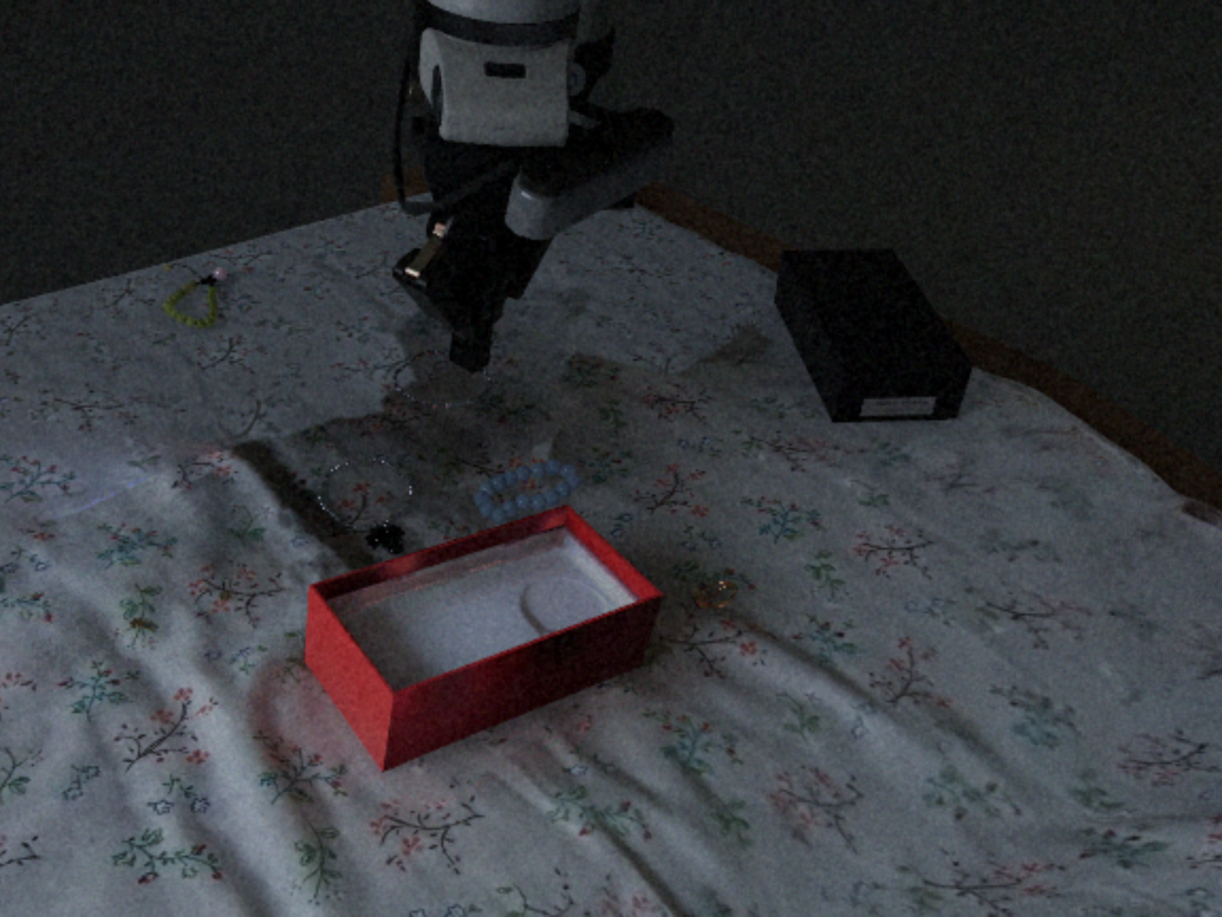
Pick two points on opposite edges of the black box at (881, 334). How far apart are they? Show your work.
Actual span ≈ 12.8 cm
Edge pixels: (791, 338), (950, 332)
Span in pixels = √((950 - 791)² + (338 - 332)²) = 159 px
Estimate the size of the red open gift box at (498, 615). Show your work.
Actual span ≈ 19.3 cm
Edge pixels: (324, 687), (629, 562)
Span in pixels = √((629 - 324)² + (687 - 562)²) = 330 px
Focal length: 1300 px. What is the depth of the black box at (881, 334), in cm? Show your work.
Depth = focal length × actual span / span in pixels = 1300 × 12.8 / 159 = 104.7 cm
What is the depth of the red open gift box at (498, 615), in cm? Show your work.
Depth = focal length × actual span / span in pixels = 1300 × 19.3 / 330 = 76.0 cm
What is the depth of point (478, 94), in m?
0.638
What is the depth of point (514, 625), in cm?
74.2
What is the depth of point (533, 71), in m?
0.653
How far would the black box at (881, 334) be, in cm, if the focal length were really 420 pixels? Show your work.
Depth = focal length × actual span / span in pixels = 420 × 12.8 / 159 = 33.8 cm
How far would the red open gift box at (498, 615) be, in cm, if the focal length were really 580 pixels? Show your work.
Depth = focal length × actual span / span in pixels = 580 × 19.3 / 330 = 33.9 cm
